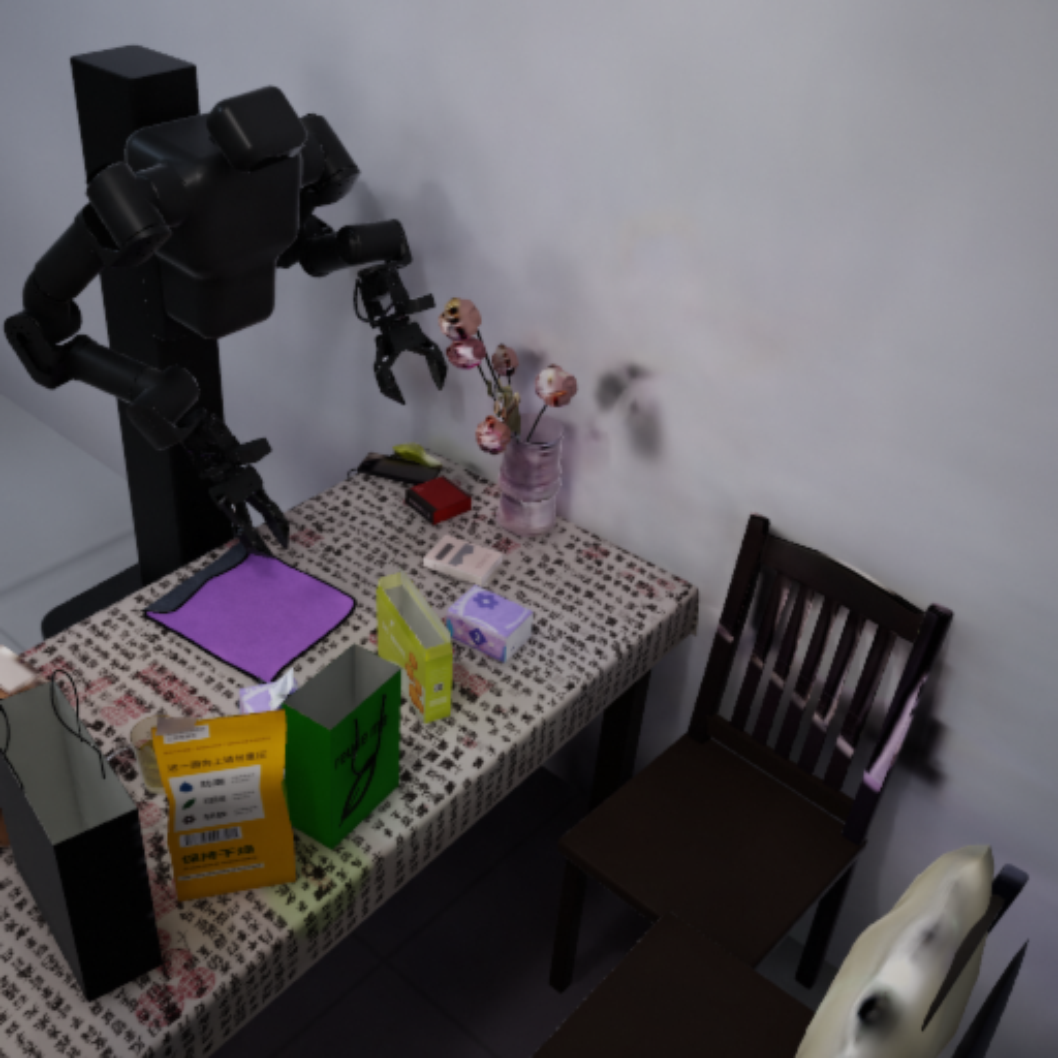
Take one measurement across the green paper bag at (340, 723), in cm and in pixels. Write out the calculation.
Physical span ≈ 28.4 cm
Endpoints: (340, 655), (340, 842)
Span in pixels = 842 - 655 = 187 px
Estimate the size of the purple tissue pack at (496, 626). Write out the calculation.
Physical span ≈ 15.0 cm
Endpoints: (452, 605), (526, 641)
Span in pixels = √((526 - 452)² + (641 - 605)²) = 82 px
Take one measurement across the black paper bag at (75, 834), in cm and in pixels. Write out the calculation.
Physical span ≈ 40.8 cm
Endpoints: (6, 698), (145, 973)
Span in pixels = √((145 - 6)² + (973 - 698)²) = 308 px
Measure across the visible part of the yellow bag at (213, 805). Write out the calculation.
Physical span ≈ 15.4 cm
Endpoints: (169, 809), (286, 800)
Span in pixels = √((286 - 169)² + (809 - 800)²) = 117 px
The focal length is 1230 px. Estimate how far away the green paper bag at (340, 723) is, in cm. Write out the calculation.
Depth = focal length × physical span / span in pixels = 1230 × 28.4 / 187 = 186.8 cm
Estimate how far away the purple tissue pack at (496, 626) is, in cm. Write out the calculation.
Depth = focal length × physical span / span in pixels = 1230 × 15.0 / 82 = 225.0 cm
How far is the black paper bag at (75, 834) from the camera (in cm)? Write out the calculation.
Depth = focal length × physical span / span in pixels = 1230 × 40.8 / 308 = 162.9 cm
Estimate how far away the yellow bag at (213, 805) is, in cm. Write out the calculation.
Depth = focal length × physical span / span in pixels = 1230 × 15.4 / 117 = 161.9 cm
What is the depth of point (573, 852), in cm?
224.4
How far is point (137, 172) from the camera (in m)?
2.035
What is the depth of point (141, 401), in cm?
211.8
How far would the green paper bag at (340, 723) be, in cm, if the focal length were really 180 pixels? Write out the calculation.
Depth = focal length × physical span / span in pixels = 180 × 28.4 / 187 = 27.3 cm
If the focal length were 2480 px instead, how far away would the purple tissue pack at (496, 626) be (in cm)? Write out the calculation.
Depth = focal length × physical span / span in pixels = 2480 × 15.0 / 82 = 453.7 cm
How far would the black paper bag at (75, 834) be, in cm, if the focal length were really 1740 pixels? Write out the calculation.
Depth = focal length × physical span / span in pixels = 1740 × 40.8 / 308 = 230.5 cm
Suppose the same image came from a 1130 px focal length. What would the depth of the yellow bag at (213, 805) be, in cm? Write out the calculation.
Depth = focal length × physical span / span in pixels = 1130 × 15.4 / 117 = 148.7 cm
